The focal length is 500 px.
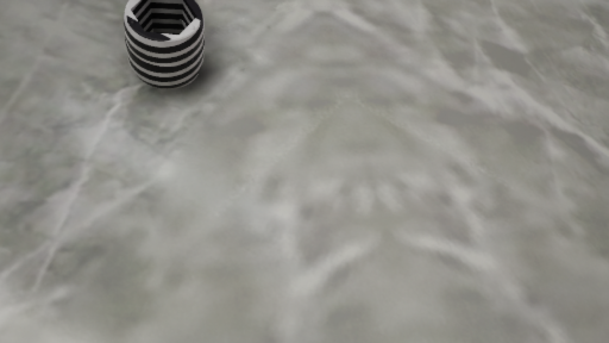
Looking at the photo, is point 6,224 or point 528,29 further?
point 528,29

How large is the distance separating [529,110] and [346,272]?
0.099 meters

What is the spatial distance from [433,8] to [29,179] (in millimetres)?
158

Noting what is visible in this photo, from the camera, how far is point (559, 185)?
0.168 m

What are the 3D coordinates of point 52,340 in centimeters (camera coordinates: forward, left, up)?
(11.4, 5.8, -3.9)

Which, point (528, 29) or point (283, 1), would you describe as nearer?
point (283, 1)

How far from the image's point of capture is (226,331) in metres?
0.122

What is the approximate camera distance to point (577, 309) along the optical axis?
14.5cm

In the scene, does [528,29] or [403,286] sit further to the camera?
[528,29]

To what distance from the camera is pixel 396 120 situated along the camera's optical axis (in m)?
0.167

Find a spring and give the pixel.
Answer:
[155, 56]

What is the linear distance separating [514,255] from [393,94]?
6.6cm

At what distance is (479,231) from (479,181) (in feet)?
0.060

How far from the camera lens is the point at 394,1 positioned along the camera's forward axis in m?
0.198

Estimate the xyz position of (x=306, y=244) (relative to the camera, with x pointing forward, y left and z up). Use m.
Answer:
(0.138, -0.001, -0.020)

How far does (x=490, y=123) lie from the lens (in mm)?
175

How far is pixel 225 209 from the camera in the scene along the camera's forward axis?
5.45 inches

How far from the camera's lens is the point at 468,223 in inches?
6.00
